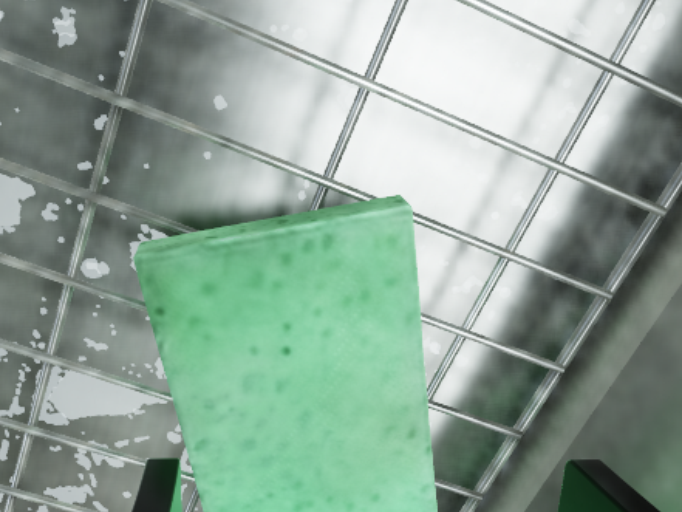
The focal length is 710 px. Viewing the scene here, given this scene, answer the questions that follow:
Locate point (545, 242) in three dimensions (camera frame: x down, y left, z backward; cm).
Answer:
(-0.1, -6.4, -24.6)

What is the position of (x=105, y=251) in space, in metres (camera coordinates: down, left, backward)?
(0.000, 0.081, -0.234)

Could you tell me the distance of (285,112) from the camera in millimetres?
229

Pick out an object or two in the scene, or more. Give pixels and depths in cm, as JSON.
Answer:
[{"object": "green sponge", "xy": [319, 370], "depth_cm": 20.6}]

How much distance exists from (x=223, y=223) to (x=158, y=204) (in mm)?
22

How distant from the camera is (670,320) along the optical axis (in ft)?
0.717

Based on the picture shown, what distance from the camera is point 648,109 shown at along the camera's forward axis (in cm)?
23.5

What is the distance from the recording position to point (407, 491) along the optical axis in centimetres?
22.3

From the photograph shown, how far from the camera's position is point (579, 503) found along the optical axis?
15.0cm

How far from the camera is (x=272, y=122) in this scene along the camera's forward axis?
229mm

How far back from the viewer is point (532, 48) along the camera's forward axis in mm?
231

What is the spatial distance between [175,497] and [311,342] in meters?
0.079

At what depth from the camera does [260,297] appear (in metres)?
0.197
